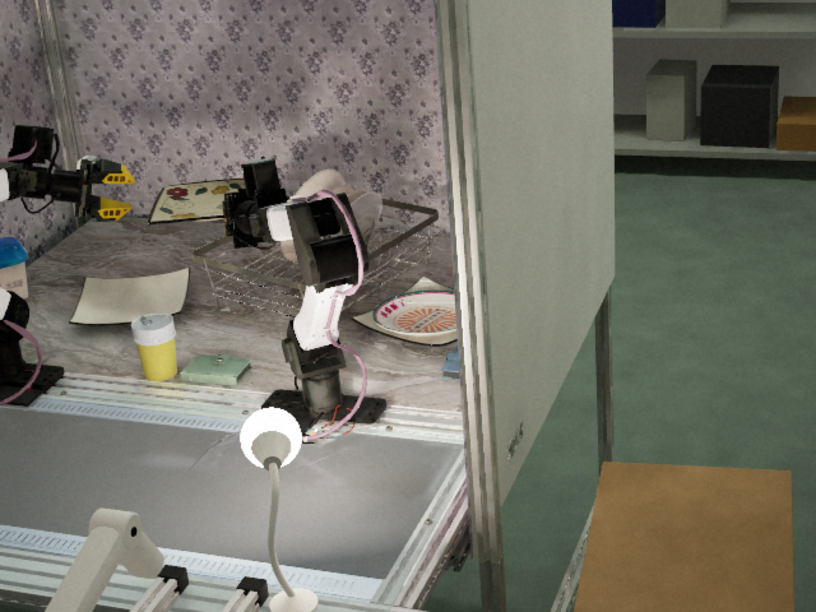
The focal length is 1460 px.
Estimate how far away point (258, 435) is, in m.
1.892
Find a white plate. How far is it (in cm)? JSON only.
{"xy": [402, 313], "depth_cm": 269.9}
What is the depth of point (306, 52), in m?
3.028
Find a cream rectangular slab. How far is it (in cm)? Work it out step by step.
Location: (156, 292)
Opposite edges: (77, 303), (187, 292)
Size in the image = √((187 - 77)² + (303 - 292)²) = 111 px
Real size ≈ 21.3 cm
Distance = focal length × real size / size in the image = 1460 × 21.3 / 111 = 280.2 cm
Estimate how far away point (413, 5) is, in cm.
290.7
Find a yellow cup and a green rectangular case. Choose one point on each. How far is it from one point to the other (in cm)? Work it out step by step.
Yellow cup: at (161, 357), depth ≈ 254.3 cm
Green rectangular case: at (212, 374), depth ≈ 253.6 cm
Offset in the image plane ≈ 9.4 cm
Depth offset = 254.3 - 253.6 = 0.7 cm
Total distance = √(offset in the image plane² + depth offset²) = √(9.4² + 0.7²) = 9.4 cm
